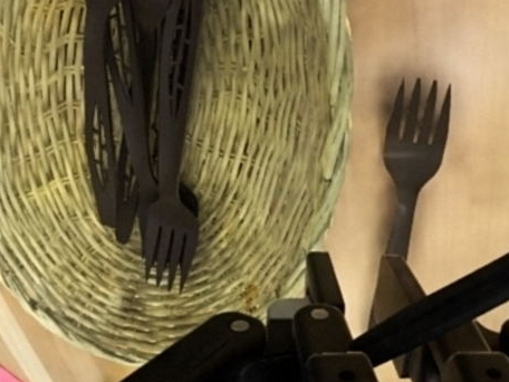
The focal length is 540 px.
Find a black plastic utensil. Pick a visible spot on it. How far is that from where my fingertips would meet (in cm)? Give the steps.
Where the fingertips would meet: pixel (352, 282), depth ≈ 16.8 cm
Black plastic utensil: pixel (404, 160), depth ≈ 21.9 cm
Ahead = object depth − fingertip depth = 21.9 − 16.8 = 5.1 cm
Right of the fingertips ≈ 3.2 cm
Down from the fingertips ≈ -4.6 cm
Total distance = √(ahead² + right² + down²) = √(5.1² + 3.2² + (-4.6)²) = 7.6 cm
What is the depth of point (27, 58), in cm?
20.6
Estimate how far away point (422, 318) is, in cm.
10.3
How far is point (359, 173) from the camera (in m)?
0.229
